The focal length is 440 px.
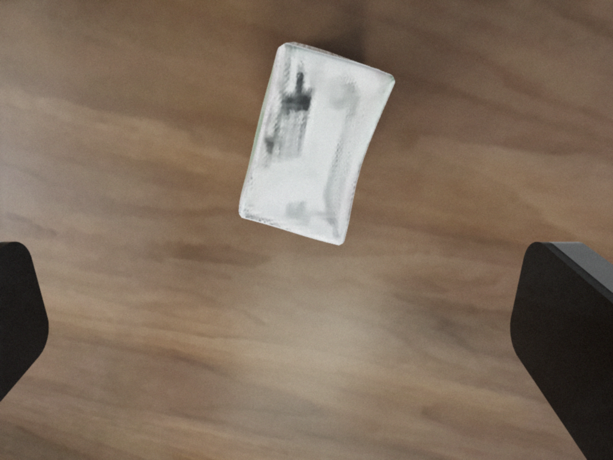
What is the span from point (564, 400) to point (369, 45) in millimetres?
209

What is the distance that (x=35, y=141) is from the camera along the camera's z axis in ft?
0.830

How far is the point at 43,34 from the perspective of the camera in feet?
0.760

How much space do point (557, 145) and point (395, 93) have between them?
0.325 ft

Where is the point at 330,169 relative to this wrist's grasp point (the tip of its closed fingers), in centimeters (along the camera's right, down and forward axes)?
(1.3, -2.9, 7.0)

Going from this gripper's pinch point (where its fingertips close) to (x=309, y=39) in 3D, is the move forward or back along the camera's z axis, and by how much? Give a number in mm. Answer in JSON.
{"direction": "forward", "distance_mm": 148}

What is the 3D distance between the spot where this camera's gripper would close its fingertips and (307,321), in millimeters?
222

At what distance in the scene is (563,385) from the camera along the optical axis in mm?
65

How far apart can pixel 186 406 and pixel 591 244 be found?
298mm

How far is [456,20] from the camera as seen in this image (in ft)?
0.753

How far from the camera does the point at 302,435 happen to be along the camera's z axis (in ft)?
1.113

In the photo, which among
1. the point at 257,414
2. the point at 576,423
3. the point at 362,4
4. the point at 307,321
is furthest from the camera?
the point at 257,414

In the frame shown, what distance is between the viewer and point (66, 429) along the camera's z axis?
1.104 ft

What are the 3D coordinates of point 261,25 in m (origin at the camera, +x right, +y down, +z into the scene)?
(-0.023, -0.106, 0.230)

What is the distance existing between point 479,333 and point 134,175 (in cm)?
24.6

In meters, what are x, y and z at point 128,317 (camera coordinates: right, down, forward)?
(-0.120, 0.059, 0.298)

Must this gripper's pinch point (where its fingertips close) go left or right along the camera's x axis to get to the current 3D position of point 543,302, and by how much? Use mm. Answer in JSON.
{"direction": "right", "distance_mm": 43}

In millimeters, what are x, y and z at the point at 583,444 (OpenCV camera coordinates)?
(38, 29, 60)

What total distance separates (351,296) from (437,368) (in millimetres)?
86

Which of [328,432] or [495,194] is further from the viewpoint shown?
[328,432]

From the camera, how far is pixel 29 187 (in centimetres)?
26.3

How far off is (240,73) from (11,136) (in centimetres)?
13.6

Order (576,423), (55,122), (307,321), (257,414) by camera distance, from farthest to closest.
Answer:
(257,414) > (307,321) > (55,122) > (576,423)

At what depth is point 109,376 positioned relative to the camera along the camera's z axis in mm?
317

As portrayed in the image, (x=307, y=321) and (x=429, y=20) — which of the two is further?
(x=307, y=321)

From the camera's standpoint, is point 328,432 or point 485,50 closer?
point 485,50

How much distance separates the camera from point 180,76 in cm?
24.0
